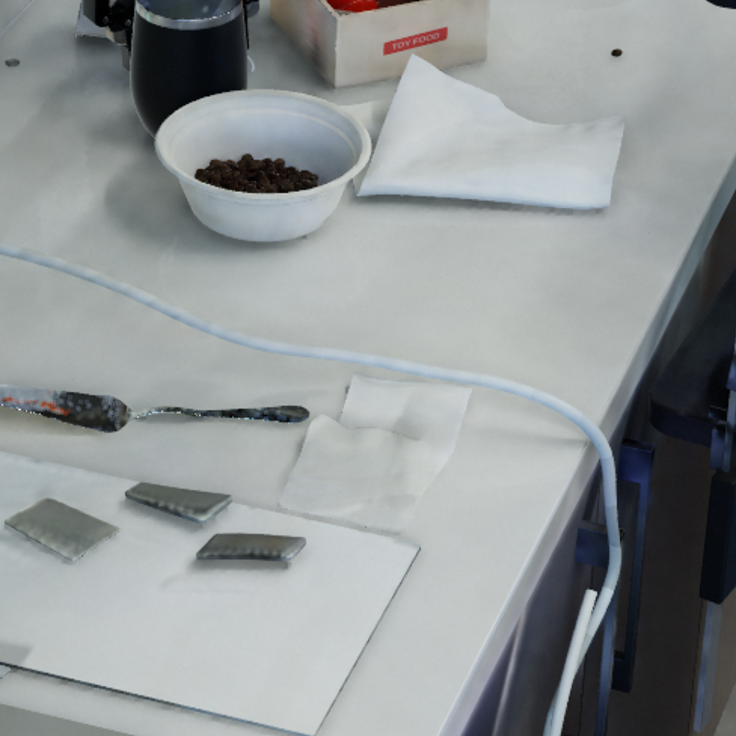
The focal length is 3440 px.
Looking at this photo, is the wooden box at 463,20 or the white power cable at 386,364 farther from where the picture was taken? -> The wooden box
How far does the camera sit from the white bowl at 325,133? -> 2.5 m
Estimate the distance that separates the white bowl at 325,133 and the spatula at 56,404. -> 0.4 m
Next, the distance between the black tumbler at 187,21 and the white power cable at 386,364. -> 0.4 m
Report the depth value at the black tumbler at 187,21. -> 2.5 m
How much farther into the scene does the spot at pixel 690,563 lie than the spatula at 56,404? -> 0.6 m
